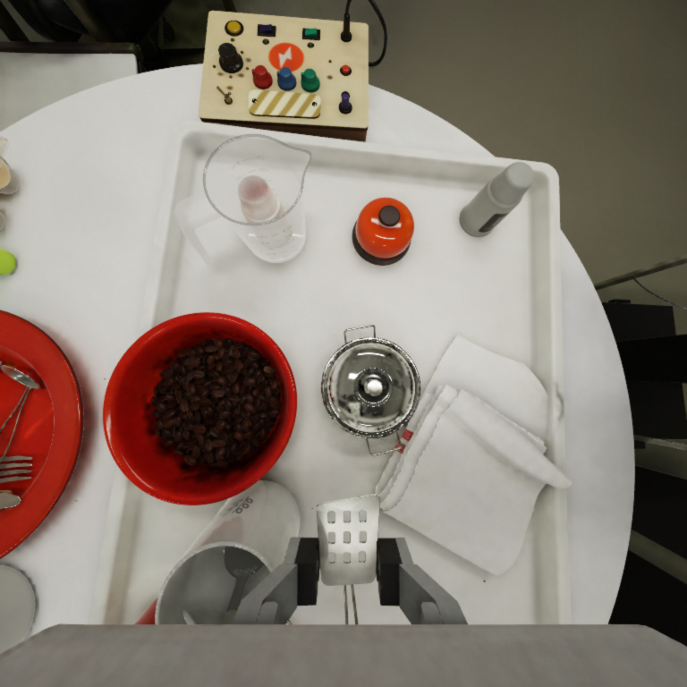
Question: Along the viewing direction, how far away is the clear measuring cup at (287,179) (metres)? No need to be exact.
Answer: 0.24m

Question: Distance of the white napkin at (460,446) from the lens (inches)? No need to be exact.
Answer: 10in

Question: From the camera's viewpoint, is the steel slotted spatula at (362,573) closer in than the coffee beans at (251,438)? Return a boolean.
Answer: true

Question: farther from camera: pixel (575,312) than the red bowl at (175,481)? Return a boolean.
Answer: true

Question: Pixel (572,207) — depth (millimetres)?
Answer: 1154mm

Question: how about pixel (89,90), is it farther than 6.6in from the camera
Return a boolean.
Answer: true

